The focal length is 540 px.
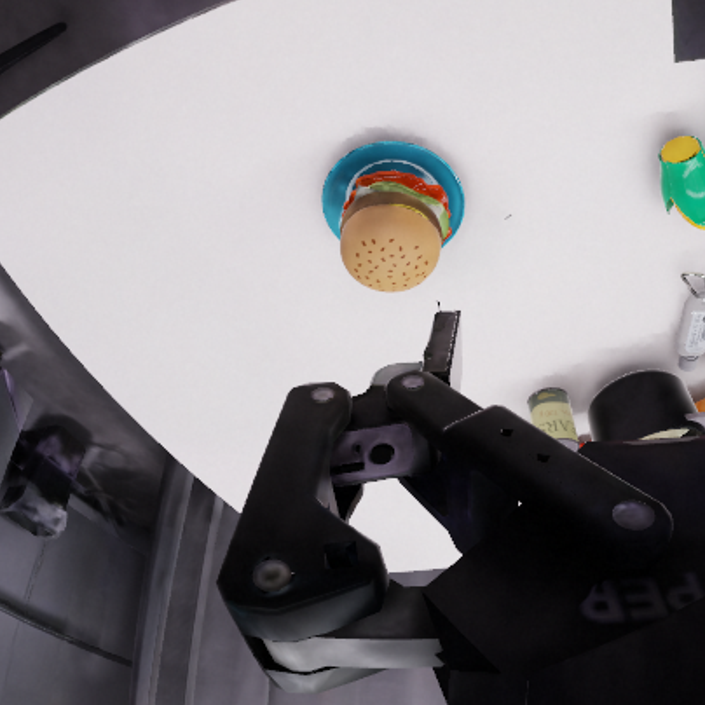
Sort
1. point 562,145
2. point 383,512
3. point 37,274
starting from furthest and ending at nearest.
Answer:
point 383,512
point 37,274
point 562,145

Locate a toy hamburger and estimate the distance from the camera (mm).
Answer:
(384,219), 310 mm

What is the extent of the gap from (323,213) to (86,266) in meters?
0.24

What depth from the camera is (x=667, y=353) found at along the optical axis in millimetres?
461

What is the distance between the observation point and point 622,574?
2.56 inches

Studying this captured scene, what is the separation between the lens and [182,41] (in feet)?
0.97

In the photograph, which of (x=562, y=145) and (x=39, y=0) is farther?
(x=39, y=0)

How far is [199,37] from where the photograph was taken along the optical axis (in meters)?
0.29

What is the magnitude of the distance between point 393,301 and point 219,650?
1560 mm

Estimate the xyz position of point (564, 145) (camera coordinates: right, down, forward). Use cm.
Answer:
(13.7, -13.5, 31.8)

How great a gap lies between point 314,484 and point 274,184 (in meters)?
0.32

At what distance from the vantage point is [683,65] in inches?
10.18

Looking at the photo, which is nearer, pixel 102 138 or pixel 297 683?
pixel 297 683

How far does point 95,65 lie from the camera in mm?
313

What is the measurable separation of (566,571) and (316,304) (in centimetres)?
39.6

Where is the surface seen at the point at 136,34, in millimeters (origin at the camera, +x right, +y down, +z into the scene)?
(-513, -653, 994)

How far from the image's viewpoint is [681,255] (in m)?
0.37

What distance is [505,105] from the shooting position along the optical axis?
0.30 m
